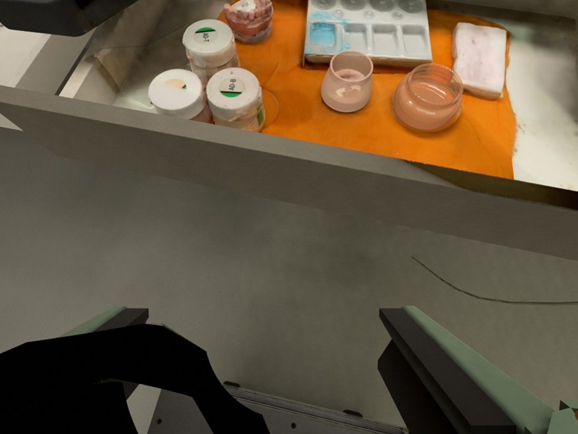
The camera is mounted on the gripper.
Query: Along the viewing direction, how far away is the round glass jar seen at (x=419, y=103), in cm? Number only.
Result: 33.1
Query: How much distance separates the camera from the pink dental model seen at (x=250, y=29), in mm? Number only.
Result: 392
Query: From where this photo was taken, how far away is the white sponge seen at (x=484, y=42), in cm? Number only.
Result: 39.8
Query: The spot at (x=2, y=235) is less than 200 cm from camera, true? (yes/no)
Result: yes
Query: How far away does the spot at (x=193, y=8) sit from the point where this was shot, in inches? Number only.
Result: 17.5
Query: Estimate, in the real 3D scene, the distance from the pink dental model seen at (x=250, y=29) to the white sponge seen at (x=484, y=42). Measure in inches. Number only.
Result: 12.4
